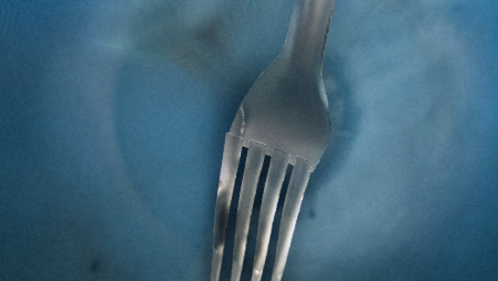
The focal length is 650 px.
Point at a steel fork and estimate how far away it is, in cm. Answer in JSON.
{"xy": [285, 111], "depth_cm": 16.1}
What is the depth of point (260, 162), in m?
0.170
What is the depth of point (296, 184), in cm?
17.1
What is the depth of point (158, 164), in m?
0.180
